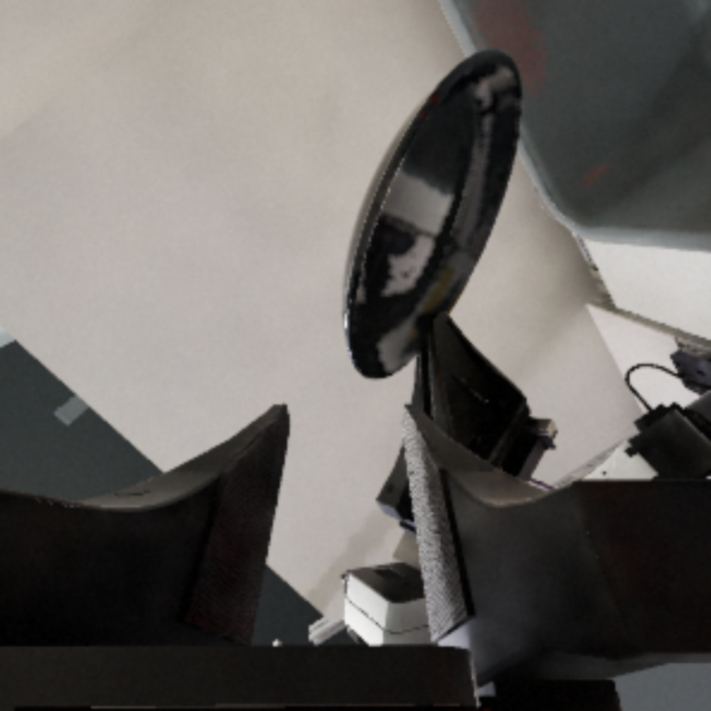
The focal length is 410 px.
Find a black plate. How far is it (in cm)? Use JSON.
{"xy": [405, 242], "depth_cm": 19.6}
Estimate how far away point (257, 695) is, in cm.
2.6
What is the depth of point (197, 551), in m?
0.076
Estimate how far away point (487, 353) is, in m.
0.774
